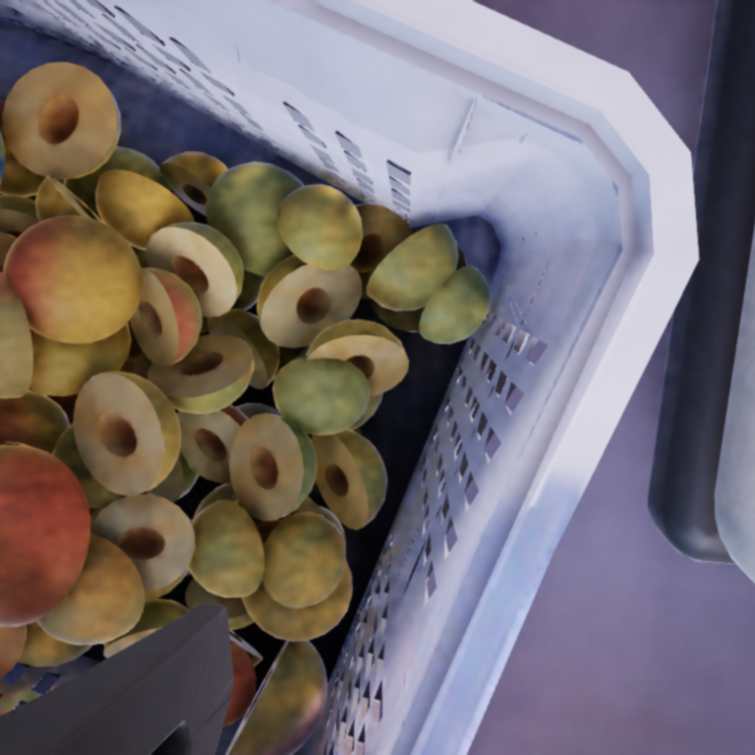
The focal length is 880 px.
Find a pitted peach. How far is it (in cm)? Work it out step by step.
Pixel: (135, 459)
Opposite edges: (98, 374), (154, 486)
Apparent size = √((154 − 98)² + (486 − 374)²) = 125 px
Actual size ≈ 5.5 cm
Depth = focal length × actual size / apparent size = 880 × 5.5 / 125 = 38.7 cm
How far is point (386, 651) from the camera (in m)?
0.328
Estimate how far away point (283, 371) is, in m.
0.410
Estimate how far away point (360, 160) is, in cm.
29.5
